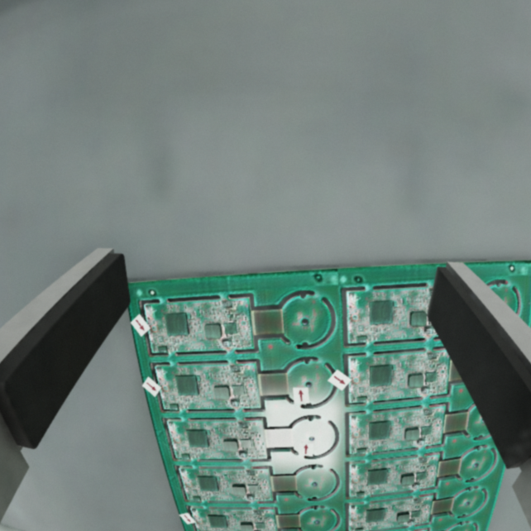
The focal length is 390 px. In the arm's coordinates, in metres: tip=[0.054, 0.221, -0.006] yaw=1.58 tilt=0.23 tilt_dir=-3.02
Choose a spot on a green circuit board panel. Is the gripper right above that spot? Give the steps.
Green circuit board panel: pixel (381, 487)
Going straight down, the gripper lands at: (284, 258)
Gap right in the picture ≈ 0.040 m
Gap up in the picture ≈ -0.083 m
Picture right, in the arm's axes = (cos(yaw), sin(yaw)) = (cos(1.58), sin(1.58)) = (-0.009, 1.000)
Picture up, in the arm's axes = (-sin(yaw), cos(yaw)) = (-1.000, -0.009)
Move = gap right * picture right + gap up * picture up = 0.040 * (-0.009, 1.000) + (-0.083) * (-1.000, -0.009) = (0.083, 0.041) m
Goal = tip + move = (0.054, 0.221) + (0.083, 0.041) = (0.137, 0.262) m
Distance to move = sqrt(0.083^2 + 0.041^2) = 0.093 m
Lined up (within 0.02 m)? 0.093 >= 0.02, so no
